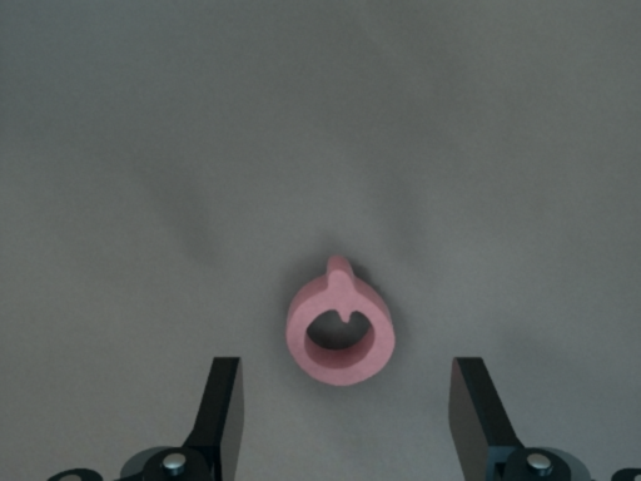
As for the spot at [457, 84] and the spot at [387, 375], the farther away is the spot at [387, 375].
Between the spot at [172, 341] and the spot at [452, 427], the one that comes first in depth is the spot at [452, 427].
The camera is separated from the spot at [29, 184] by 19.4 cm.
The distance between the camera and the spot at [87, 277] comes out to 20.5 cm.
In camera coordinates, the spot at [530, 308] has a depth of 20.9 cm.
